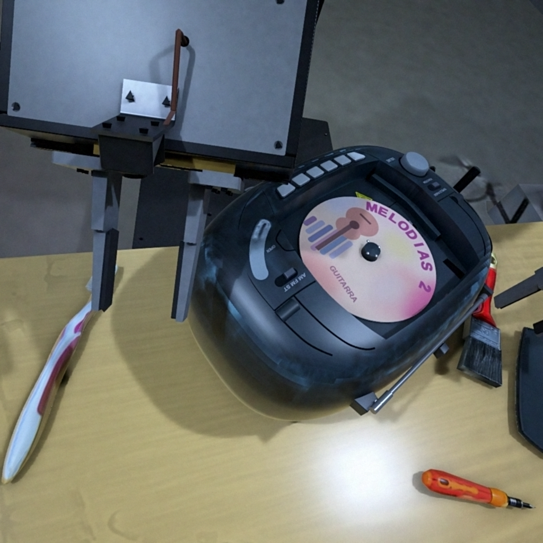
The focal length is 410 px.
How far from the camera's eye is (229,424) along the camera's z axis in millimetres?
352

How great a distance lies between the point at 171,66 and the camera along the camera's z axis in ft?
0.663

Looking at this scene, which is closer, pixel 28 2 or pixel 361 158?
pixel 28 2

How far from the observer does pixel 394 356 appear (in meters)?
0.280

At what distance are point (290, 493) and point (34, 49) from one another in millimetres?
349

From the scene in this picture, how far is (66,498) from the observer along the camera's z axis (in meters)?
0.298

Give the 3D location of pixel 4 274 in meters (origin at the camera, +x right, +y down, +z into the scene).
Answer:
(-0.241, 0.003, 0.368)

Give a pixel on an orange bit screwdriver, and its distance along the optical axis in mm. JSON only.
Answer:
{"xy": [481, 492], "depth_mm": 361}

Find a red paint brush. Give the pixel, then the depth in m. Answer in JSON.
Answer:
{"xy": [482, 368], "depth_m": 0.430}

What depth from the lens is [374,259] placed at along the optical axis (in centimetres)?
33.0

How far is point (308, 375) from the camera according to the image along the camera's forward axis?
26.2cm

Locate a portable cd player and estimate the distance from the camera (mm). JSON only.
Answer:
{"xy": [266, 287], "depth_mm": 274}

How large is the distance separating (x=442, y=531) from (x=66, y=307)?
0.384 meters

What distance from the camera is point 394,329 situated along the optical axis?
1.004 ft

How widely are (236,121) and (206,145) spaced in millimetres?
20

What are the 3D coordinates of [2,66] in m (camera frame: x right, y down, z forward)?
(-0.133, -0.102, 0.202)

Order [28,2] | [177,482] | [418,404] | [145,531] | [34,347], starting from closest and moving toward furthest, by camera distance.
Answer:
[28,2] → [145,531] → [177,482] → [34,347] → [418,404]

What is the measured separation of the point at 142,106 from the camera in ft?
0.664

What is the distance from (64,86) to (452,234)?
0.308 m

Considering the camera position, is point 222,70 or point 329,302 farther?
point 329,302
